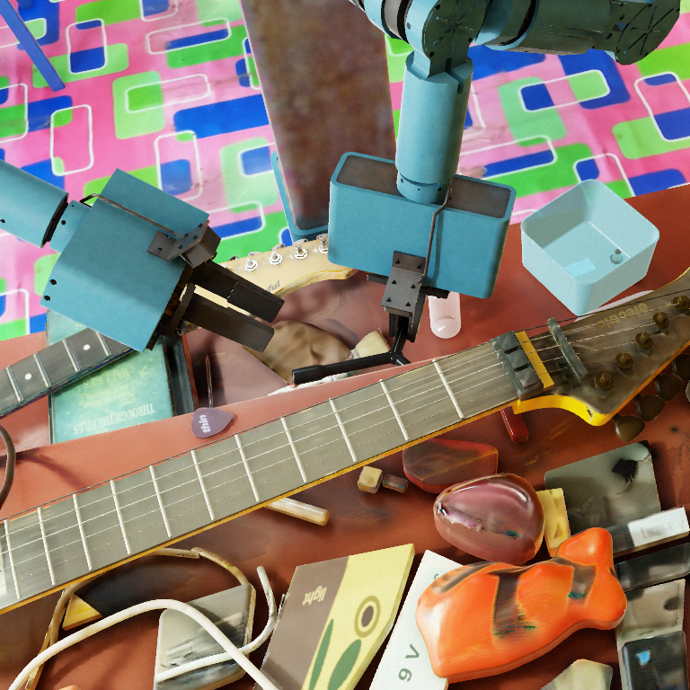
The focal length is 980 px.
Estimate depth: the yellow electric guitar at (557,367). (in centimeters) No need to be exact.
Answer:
Approx. 59 cm.
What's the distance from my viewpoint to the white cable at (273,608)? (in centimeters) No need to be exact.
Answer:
Approx. 57 cm.
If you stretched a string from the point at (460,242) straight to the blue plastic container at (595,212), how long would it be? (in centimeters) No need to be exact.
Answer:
Approx. 33 cm.
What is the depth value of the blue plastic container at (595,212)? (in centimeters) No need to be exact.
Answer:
Approx. 104 cm.
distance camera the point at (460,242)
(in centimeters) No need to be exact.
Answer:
Approx. 77 cm.
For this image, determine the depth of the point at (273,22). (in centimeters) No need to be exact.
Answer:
Approx. 87 cm.
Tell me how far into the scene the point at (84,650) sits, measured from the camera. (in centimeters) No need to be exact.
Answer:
Approx. 59 cm.
